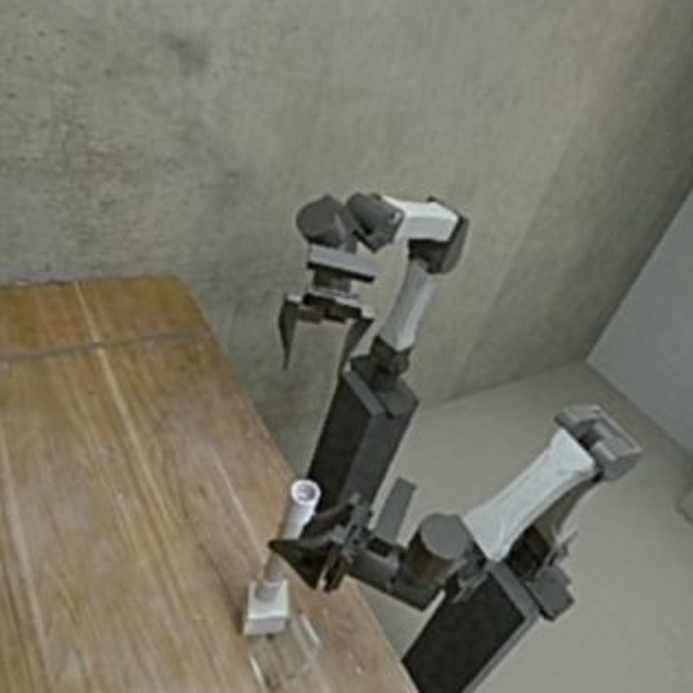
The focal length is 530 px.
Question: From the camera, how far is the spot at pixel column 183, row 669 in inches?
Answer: It's about 29.9 inches away.

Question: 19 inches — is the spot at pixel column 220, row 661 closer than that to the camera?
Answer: nope

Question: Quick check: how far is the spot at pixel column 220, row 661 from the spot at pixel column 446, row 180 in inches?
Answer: It's about 54.1 inches.

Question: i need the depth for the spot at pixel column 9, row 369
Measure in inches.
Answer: Around 42.6 inches.

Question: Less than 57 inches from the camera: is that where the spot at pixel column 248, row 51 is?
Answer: yep

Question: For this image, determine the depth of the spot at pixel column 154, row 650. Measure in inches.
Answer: Depth: 30.4 inches.

